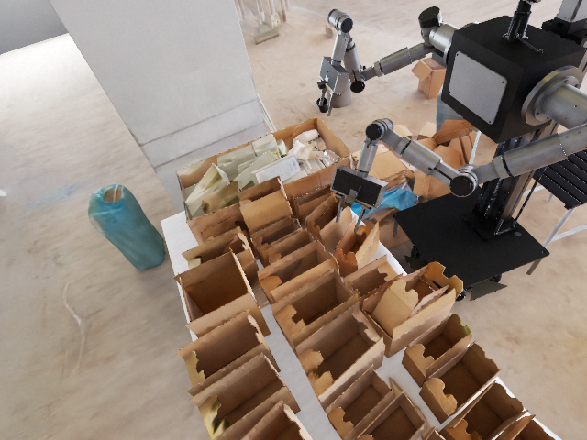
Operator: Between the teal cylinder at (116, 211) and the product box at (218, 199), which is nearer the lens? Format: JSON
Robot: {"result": "product box"}
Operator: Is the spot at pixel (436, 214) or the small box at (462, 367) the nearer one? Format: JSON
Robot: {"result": "small box at (462, 367)"}
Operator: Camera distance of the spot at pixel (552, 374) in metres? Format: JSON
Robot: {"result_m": 1.49}
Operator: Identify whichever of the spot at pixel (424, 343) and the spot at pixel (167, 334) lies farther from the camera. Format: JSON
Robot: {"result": "spot at pixel (167, 334)"}
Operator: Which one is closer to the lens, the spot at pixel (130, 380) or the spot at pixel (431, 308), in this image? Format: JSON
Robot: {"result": "spot at pixel (431, 308)"}
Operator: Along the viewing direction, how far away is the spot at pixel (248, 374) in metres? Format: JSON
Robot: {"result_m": 0.93}
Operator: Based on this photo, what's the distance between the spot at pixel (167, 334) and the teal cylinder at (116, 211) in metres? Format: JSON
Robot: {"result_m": 0.74}
